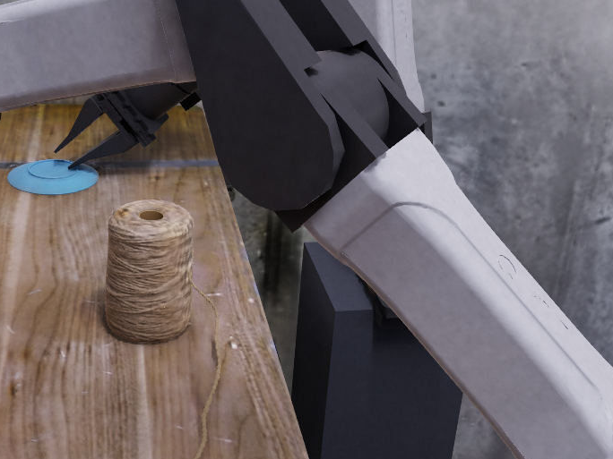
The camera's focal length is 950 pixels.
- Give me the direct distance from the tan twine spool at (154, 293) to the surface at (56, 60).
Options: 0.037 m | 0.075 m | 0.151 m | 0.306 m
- 0.306 m
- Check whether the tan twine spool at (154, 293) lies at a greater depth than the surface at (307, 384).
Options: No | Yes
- No
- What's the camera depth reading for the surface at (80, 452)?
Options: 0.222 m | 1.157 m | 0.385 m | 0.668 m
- 0.668 m
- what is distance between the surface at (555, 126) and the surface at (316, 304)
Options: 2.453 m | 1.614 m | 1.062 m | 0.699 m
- 0.699 m
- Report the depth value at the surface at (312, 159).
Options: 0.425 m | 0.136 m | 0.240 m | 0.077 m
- 0.425 m
